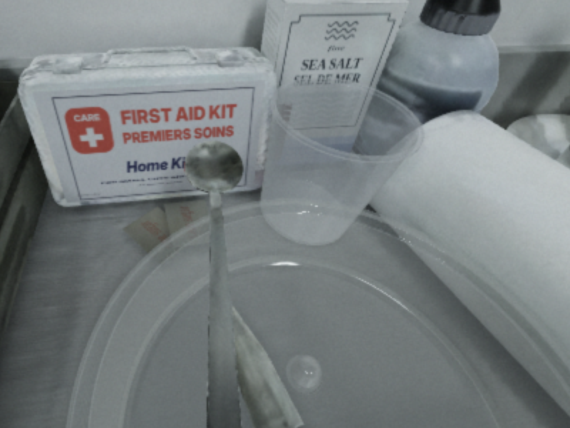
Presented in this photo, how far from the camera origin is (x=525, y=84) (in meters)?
0.475

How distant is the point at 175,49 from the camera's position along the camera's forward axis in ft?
0.901

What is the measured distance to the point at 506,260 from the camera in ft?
0.853

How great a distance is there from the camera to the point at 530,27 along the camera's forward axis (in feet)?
1.449

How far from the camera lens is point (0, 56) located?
0.876ft

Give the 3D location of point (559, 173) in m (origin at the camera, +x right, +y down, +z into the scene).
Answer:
(0.168, -0.031, 0.276)

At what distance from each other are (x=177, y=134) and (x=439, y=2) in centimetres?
23.1

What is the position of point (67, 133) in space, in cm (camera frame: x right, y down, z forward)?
(-17.8, -6.6, 24.5)

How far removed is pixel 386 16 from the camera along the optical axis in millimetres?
288

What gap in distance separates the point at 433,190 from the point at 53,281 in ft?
0.978

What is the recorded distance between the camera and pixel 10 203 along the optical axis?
0.776 ft

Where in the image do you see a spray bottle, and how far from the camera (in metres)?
(465, 76), 0.305 metres

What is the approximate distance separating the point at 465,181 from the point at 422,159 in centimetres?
3.4

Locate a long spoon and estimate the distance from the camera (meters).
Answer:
[224, 418], 0.129 meters

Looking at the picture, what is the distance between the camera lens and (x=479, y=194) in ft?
0.900
